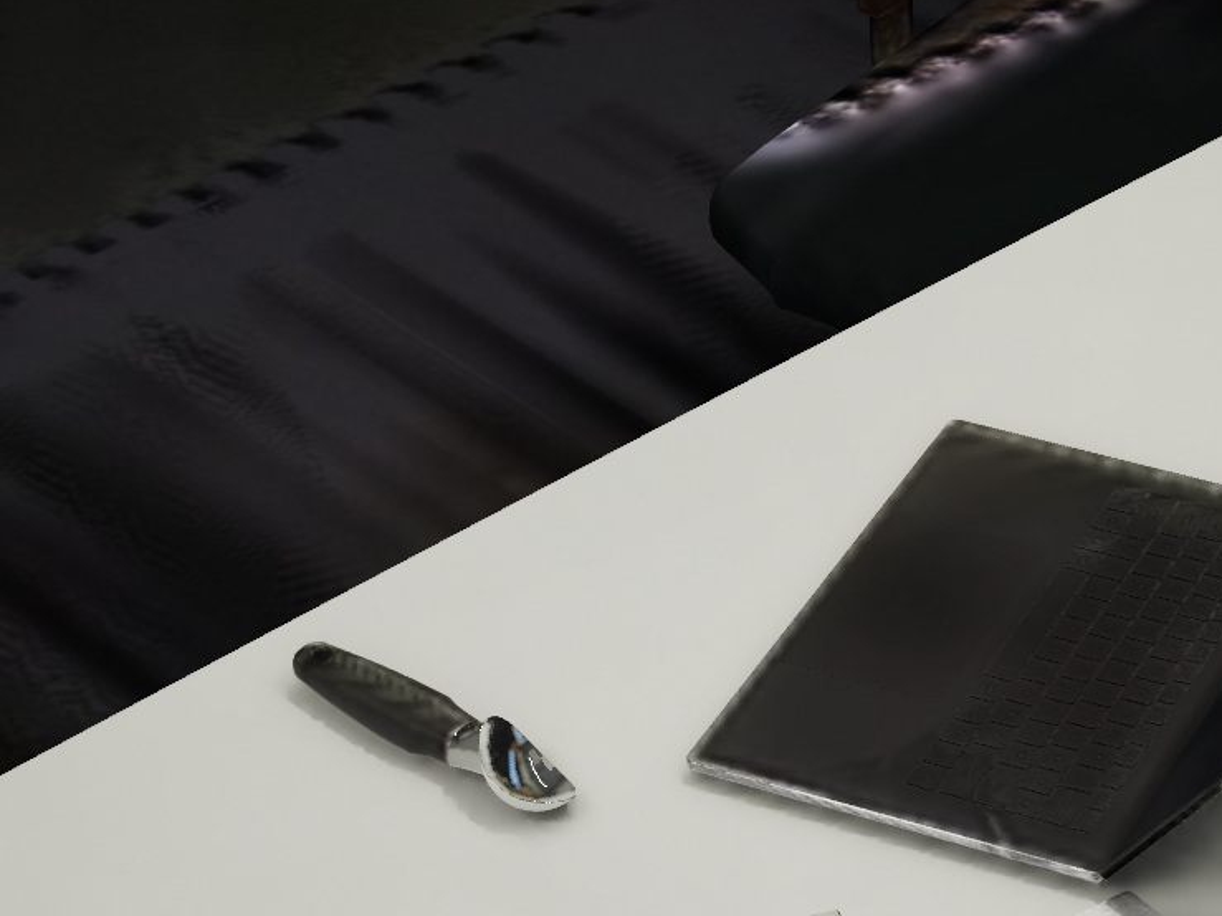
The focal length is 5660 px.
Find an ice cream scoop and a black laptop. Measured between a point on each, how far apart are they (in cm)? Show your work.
Ice cream scoop: pixel (439, 716), depth ≈ 287.9 cm
Black laptop: pixel (1057, 680), depth ≈ 292.8 cm
Difference in the image plane ≈ 31.7 cm
Depth difference = 292.8 - 287.9 = 4.9 cm
Straight-line distance = √(difference in the image plane² + depth difference²) = √(31.7² + 4.9²) = 32.1 cm
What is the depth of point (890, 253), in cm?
385.8
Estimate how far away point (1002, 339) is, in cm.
322.4
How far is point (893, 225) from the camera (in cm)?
388.2
